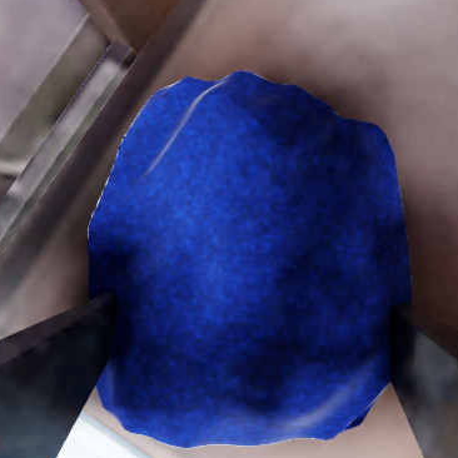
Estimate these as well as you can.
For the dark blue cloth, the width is 9.8 cm.
